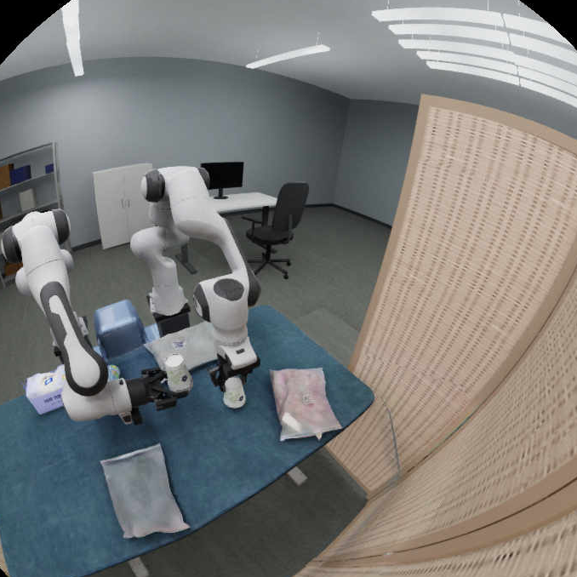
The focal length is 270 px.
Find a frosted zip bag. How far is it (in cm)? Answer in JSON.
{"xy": [295, 419], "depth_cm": 74.6}
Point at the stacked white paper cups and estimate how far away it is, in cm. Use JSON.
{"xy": [232, 388], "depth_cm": 74.7}
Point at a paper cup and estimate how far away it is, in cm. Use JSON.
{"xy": [180, 379], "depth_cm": 64.8}
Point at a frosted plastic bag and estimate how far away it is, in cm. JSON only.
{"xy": [152, 505], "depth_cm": 46.5}
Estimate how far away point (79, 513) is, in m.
0.402
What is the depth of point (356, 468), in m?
1.221
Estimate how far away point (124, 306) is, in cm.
108.1
